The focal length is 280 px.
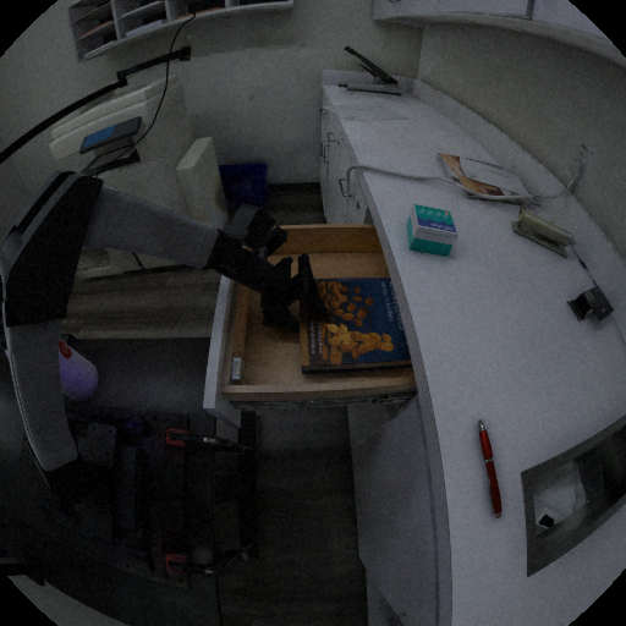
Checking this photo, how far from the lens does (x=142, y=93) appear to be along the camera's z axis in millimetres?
726

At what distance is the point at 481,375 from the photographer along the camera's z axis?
13.07 inches

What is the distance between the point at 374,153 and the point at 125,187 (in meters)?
1.162

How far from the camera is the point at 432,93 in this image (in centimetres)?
109.4

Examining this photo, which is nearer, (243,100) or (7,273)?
(7,273)

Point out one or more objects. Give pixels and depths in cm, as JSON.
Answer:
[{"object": "cord", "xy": [574, 166], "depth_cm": 43.9}]

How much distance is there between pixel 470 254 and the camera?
462mm

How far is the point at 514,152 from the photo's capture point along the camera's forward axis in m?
0.668

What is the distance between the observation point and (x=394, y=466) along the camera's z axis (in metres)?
0.448

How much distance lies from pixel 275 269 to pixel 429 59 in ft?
5.455

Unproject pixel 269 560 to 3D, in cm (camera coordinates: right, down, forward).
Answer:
(-17.2, 98.1, 78.5)

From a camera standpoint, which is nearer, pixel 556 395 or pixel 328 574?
pixel 556 395

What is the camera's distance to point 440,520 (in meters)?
0.249

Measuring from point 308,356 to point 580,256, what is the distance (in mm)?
757

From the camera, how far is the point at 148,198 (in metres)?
1.129

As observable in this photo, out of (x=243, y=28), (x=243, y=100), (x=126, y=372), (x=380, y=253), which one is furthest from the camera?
(x=243, y=100)

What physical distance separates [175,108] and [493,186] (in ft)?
4.666

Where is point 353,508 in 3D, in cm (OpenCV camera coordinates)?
(16.4, 78.1, 91.7)
